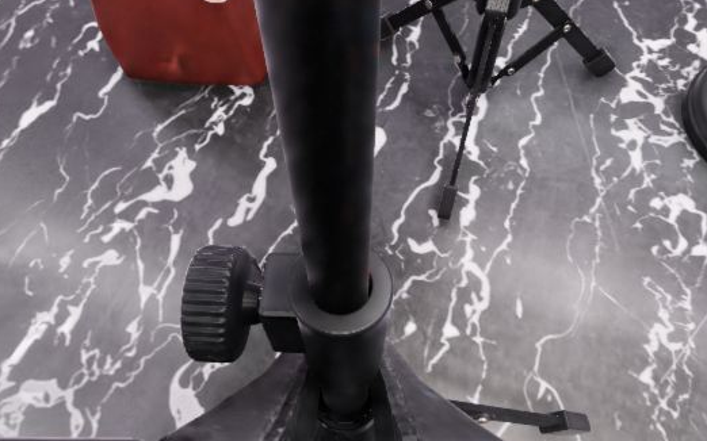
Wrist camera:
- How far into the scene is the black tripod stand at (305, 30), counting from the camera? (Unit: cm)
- 3.6 cm
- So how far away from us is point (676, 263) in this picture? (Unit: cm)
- 27.7 cm
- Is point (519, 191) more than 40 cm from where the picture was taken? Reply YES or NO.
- NO
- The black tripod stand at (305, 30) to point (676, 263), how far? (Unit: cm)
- 30.4 cm
